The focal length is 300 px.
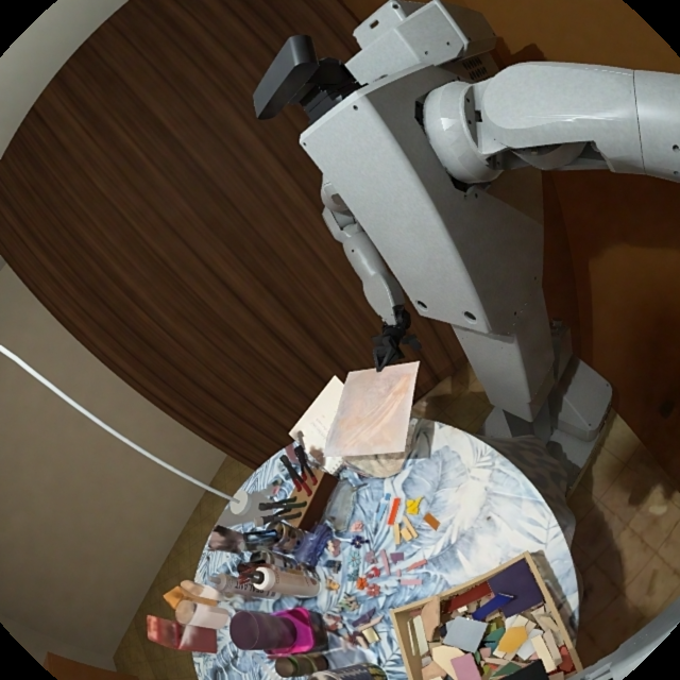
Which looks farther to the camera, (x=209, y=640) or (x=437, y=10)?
(x=209, y=640)

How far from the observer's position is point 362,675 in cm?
32.7

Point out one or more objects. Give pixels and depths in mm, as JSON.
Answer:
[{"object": "purple cup", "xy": [247, 623], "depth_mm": 462}, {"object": "pink tile", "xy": [461, 660], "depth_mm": 289}, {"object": "pale pinkish sheet", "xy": [380, 405], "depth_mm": 747}, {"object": "brick red tile", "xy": [449, 606], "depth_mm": 396}, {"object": "grey tile", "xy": [463, 636], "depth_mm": 326}]

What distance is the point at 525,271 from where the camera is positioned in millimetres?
500

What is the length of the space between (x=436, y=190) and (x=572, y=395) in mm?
953

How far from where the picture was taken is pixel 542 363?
64.3 centimetres

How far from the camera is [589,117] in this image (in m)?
0.158

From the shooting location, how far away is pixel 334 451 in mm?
747

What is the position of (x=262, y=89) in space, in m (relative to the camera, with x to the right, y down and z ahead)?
(-0.107, -0.348, 0.314)

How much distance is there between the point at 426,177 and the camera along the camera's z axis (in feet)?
1.100

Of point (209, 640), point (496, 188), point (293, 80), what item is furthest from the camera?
point (209, 640)

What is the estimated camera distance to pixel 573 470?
2.712 feet

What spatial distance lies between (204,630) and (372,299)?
4.074 feet

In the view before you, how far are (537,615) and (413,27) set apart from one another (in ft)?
3.132

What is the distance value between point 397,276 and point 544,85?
41.9 cm

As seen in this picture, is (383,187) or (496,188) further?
(496,188)

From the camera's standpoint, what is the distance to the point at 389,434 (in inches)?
26.69

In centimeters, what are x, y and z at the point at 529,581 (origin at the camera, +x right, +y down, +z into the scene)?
(32.2, 41.0, 32.8)
